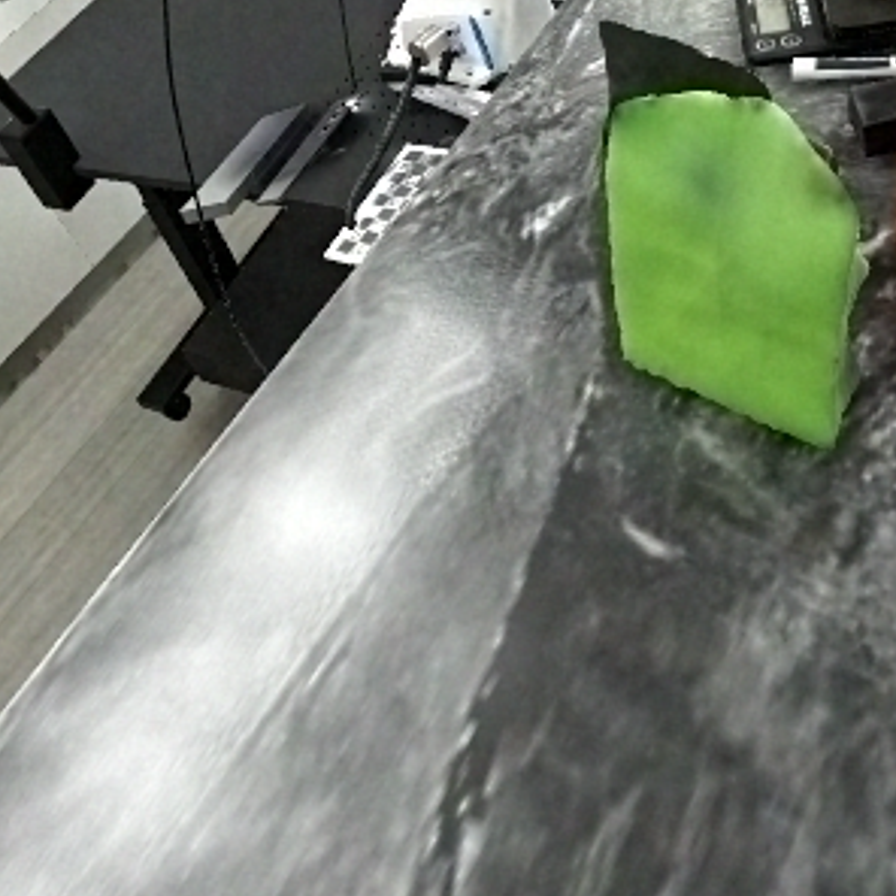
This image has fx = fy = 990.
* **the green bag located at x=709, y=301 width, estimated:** 15 centimetres
